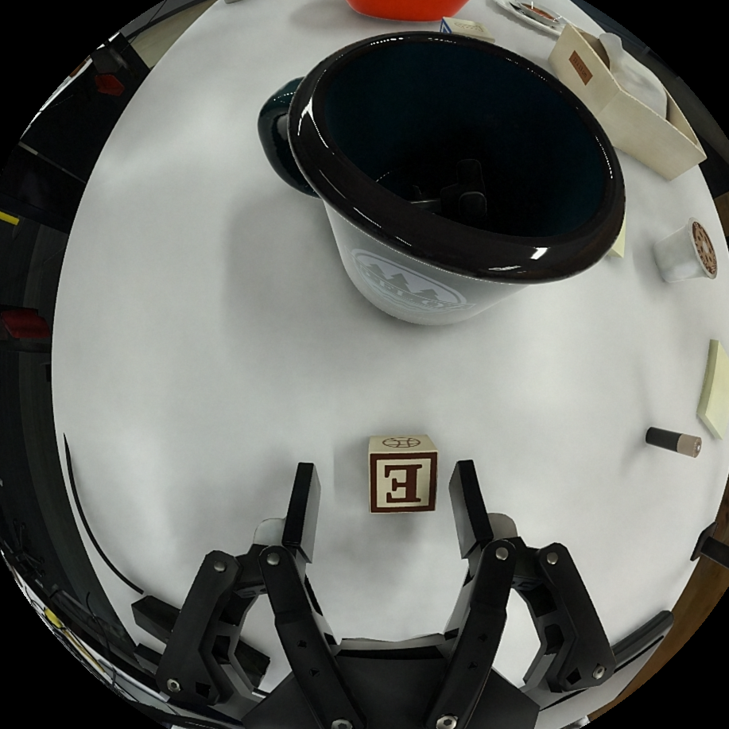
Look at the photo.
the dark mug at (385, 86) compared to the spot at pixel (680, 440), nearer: the dark mug at (385, 86)
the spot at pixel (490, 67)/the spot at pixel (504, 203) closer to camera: the spot at pixel (490, 67)
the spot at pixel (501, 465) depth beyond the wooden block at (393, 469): 2.7 cm
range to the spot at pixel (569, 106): 5.1 cm
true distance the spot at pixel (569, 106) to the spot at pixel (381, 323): 13.0 cm
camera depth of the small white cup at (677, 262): 11.1 cm
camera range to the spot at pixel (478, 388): 14.2 cm
